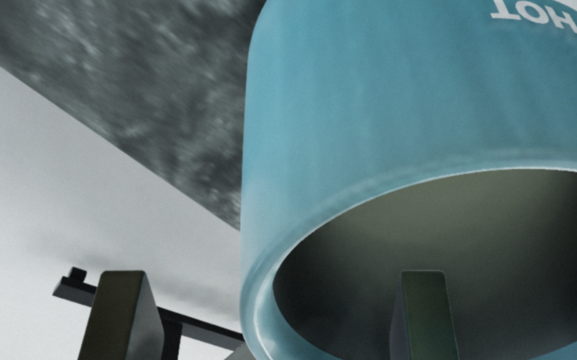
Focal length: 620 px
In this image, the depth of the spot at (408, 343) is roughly 3.7 in.
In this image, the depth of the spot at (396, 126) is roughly 3.5 in.
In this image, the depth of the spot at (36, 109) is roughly 50.8 in.
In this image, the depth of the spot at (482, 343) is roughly 5.6 in.
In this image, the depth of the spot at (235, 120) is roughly 7.4 in.
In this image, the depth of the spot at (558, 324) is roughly 5.3 in.
